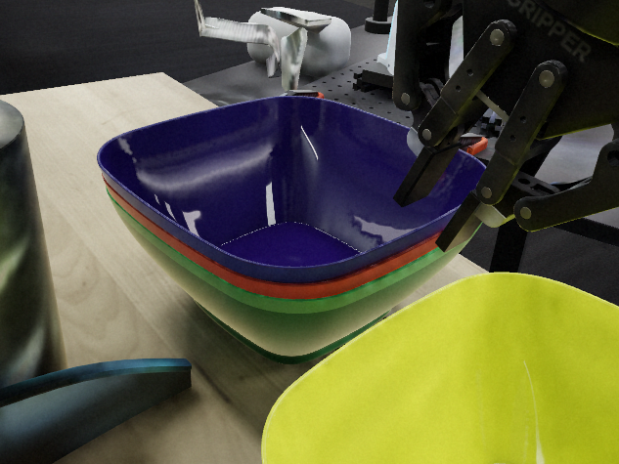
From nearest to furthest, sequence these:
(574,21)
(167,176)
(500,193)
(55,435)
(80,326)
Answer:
(574,21) < (500,193) < (55,435) < (80,326) < (167,176)

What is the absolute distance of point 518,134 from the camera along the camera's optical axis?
248 mm

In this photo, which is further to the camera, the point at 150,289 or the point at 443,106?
the point at 150,289

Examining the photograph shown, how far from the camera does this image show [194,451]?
12.59 inches

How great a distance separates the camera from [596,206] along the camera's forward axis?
0.238m

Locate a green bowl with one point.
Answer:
(346, 315)

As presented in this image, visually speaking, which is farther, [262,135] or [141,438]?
[262,135]

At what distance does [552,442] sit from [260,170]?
0.268 metres

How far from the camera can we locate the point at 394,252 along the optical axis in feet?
1.034

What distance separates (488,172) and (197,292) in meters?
0.164

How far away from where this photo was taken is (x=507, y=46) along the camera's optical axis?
0.787 ft

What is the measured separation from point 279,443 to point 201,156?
10.05 inches

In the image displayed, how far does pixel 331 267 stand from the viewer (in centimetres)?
28.7

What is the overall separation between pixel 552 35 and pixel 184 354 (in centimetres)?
26.3

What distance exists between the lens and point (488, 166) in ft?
0.878

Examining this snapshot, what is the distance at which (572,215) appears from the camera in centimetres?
24.6

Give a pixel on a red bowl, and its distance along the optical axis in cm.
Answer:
[345,282], 29.7 cm

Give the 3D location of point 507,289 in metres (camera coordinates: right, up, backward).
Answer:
(0.100, -0.029, -0.325)

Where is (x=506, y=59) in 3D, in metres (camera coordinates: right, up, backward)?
(0.076, 0.067, -0.248)
